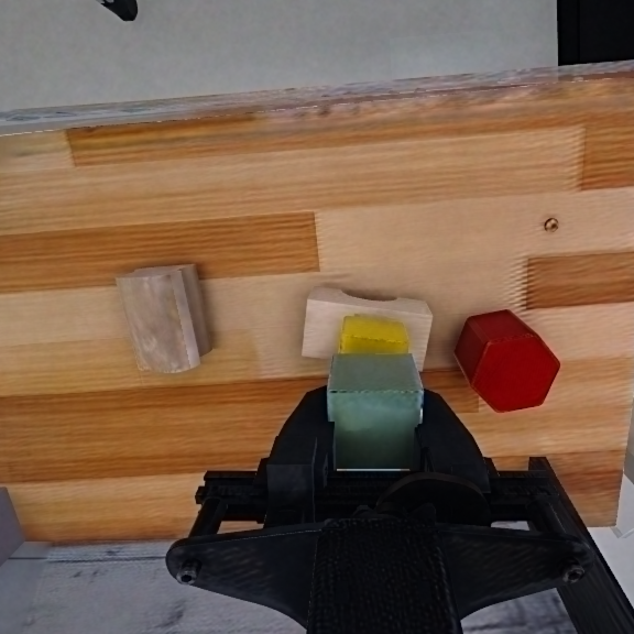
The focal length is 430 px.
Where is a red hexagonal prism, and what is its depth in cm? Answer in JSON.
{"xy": [509, 363], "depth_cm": 19.9}
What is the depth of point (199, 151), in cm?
21.2
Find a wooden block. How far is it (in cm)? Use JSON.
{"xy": [171, 348], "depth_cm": 20.9}
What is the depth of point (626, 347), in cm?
24.0
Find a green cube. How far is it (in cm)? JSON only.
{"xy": [367, 439], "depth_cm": 13.9}
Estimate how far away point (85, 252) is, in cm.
22.8
